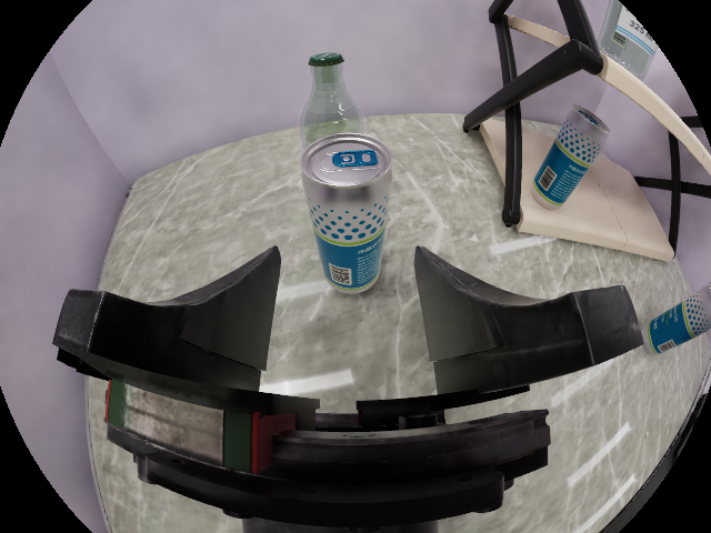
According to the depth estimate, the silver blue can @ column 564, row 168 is 20.5 cm from the camera.
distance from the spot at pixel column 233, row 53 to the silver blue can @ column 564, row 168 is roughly 45.5 cm
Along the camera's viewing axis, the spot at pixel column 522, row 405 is 17.9 cm out.
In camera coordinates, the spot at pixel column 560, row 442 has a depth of 15.3 cm.
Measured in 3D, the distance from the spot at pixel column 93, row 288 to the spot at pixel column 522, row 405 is 57.5 cm.
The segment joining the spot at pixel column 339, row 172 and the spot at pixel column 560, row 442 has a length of 30.6 cm.
